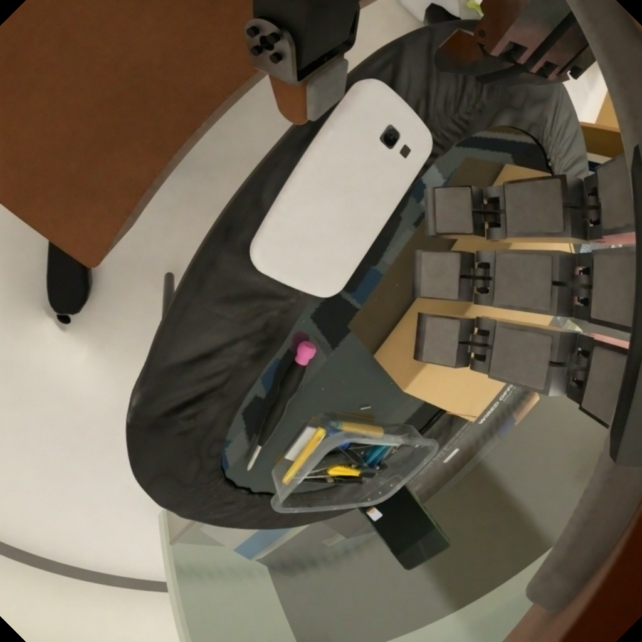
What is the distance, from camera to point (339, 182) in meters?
0.141

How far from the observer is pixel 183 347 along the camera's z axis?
0.542 ft

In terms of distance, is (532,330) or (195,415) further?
(195,415)

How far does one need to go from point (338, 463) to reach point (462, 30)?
0.365 meters

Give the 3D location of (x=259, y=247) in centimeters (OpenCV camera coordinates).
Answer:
(-3.0, -3.7, 14.4)

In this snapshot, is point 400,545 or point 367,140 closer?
point 367,140

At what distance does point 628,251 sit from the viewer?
0.214 ft

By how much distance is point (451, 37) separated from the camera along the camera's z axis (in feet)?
0.324

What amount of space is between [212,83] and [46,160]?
154 mm

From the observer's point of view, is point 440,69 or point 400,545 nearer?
point 440,69

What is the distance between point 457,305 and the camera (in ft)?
0.623

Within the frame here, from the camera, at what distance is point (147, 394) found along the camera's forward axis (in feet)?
0.558

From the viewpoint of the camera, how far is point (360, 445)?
0.276m

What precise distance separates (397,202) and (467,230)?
0.044 metres

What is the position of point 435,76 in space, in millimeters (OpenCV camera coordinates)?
(71, -151, 133)

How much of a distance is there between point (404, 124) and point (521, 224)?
8.2cm

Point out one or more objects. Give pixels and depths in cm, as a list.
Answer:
- black phone (399, 532): 34.3 cm
- clear plastic tool tray (309, 445): 23.2 cm
- white back cover (352, 194): 14.8 cm

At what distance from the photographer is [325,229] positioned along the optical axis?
153 mm
